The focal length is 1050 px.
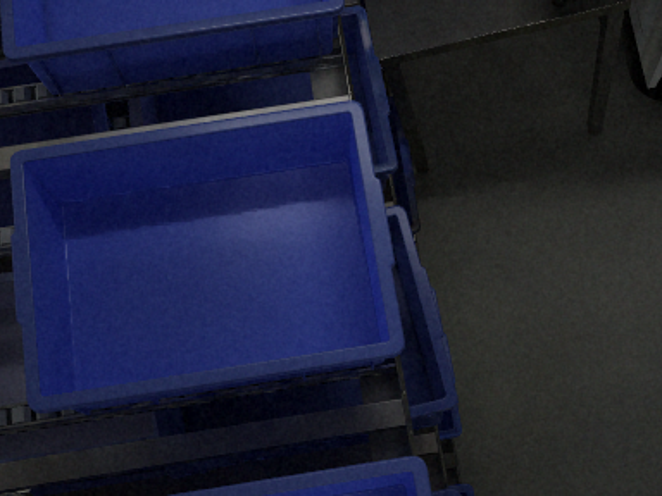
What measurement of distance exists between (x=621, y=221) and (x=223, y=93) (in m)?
1.205

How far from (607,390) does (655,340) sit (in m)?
0.183

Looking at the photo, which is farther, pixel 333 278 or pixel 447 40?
pixel 447 40

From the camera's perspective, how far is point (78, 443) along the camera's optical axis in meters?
2.026

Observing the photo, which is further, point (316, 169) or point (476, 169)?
point (476, 169)

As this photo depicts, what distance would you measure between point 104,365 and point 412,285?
1.831 feet

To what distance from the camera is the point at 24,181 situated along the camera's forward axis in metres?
1.426

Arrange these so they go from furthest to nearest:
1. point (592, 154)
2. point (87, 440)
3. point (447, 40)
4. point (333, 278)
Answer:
point (592, 154)
point (447, 40)
point (87, 440)
point (333, 278)

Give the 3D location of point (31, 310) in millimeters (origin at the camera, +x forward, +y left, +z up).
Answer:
(1370, 389, -82)

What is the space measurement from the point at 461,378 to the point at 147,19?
1.473 meters

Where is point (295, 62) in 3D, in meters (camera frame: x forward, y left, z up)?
(1.649, 0.056, 0.292)

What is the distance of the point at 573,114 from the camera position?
115.04 inches

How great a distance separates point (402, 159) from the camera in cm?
257.9

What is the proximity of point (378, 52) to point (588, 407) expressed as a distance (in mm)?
1124

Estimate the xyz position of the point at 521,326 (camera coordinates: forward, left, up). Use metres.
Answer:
(2.797, -0.511, -0.210)

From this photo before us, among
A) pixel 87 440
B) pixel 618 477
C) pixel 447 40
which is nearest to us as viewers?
pixel 87 440

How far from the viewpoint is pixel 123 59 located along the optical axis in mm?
1562

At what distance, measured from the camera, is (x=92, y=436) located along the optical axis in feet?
6.657

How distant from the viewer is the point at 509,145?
2932 millimetres

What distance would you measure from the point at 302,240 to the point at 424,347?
15.29 inches

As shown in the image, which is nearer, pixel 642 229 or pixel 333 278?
pixel 333 278

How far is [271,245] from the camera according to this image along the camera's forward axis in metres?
1.555

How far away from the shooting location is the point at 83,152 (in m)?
1.431
